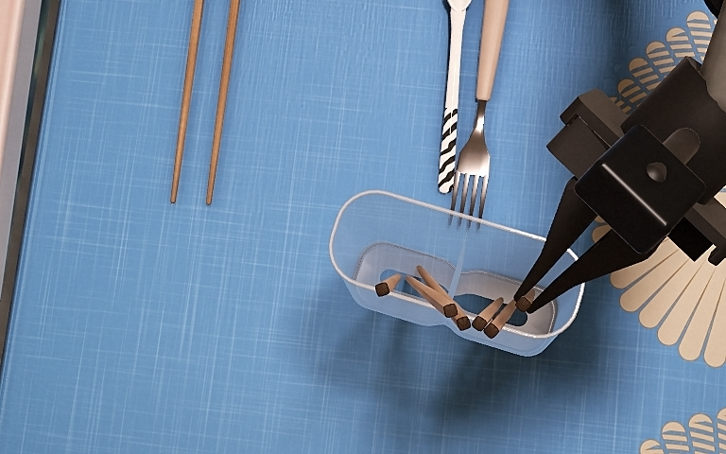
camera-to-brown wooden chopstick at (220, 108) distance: 91 cm
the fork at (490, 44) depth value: 91 cm
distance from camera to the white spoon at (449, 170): 89 cm
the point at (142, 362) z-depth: 89 cm
